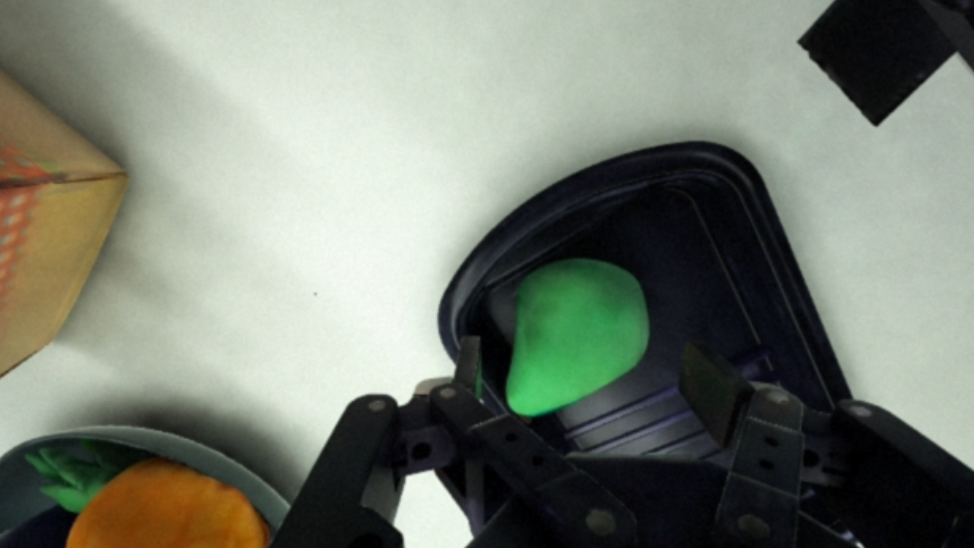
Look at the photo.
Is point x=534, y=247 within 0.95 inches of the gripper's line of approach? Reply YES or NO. NO.
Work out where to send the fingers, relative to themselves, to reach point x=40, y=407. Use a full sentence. The fingertips need to go 14.1 inches to the left, 3.8 inches down and 3.8 inches forward.
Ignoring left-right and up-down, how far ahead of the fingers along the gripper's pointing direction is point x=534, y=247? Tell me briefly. 1.5 inches more.
